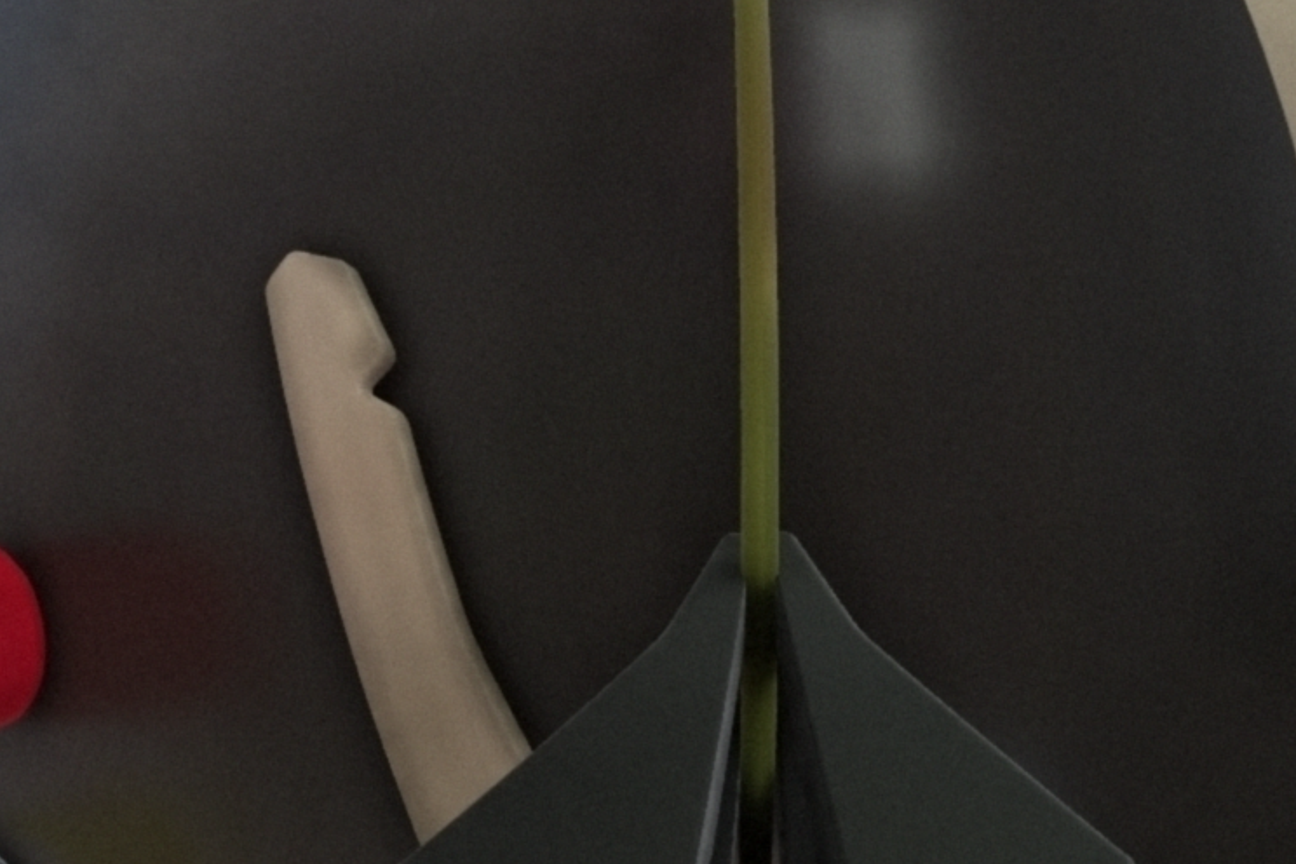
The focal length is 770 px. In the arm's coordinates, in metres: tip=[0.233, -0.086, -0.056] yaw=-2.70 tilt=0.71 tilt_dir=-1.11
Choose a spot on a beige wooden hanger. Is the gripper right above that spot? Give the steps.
Beige wooden hanger: pixel (431, 661)
Going straight down, the gripper lands at: (758, 557)
Gap right in the picture ≈ -0.065 m
Gap up in the picture ≈ -0.022 m
Picture right, in the arm's axes = (cos(yaw), sin(yaw)) = (cos(-2.70), sin(-2.70)) = (-0.904, -0.427)
Picture up, in the arm's axes = (-sin(yaw), cos(yaw)) = (0.427, -0.904)
Move = gap right × picture right + gap up × picture up = -0.065 × (-0.904, -0.427) + (-0.022) × (0.427, -0.904) = (0.049, 0.048) m
Goal = tip + move = (0.233, -0.086) + (0.049, 0.048) = (0.282, -0.038) m
Distance to move = √(0.049² + 0.048²) = 0.069 m
Lined up (within 0.02 m)? 0.069 ≥ 0.02, so no
